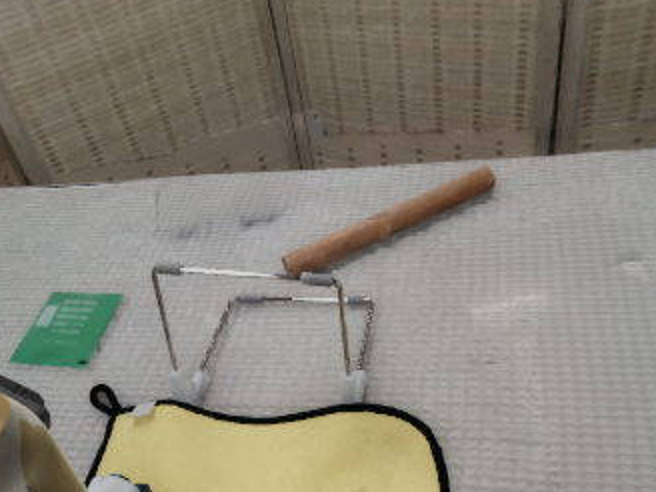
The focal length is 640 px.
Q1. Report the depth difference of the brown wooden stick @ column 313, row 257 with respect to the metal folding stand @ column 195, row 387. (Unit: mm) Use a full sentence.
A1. Behind the metal folding stand @ column 195, row 387, at a greater camera distance, sits the brown wooden stick @ column 313, row 257, by 98mm.

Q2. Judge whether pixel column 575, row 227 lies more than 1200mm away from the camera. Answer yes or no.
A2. No.

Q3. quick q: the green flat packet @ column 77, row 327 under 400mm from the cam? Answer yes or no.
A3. No.

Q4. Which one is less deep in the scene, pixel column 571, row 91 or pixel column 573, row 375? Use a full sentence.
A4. From the camera's viewpoint, the closer of pixel column 571, row 91 and pixel column 573, row 375 is pixel column 573, row 375.

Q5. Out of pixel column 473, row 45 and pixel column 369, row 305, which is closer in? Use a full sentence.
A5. Between pixel column 473, row 45 and pixel column 369, row 305, the one more in the foreground is pixel column 369, row 305.

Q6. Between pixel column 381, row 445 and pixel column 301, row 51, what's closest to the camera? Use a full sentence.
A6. Comparing how far pixel column 381, row 445 and pixel column 301, row 51 are from the camera, the nearer is pixel column 381, row 445.

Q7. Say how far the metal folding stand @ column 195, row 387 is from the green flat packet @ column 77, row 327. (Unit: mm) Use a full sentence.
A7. distance from the metal folding stand @ column 195, row 387 to the green flat packet @ column 77, row 327 is roughly 174mm

